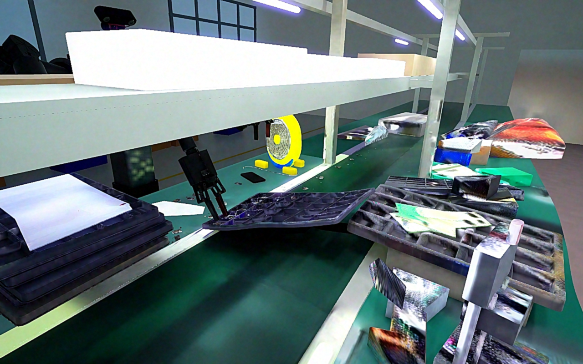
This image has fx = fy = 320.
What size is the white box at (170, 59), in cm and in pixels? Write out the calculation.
True size ≈ 46.4 cm
Edges: (70, 59), (306, 59)
Size in the image = 306 - 70 = 236 px
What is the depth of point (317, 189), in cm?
159.2
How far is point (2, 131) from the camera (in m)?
0.285
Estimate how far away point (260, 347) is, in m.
0.691
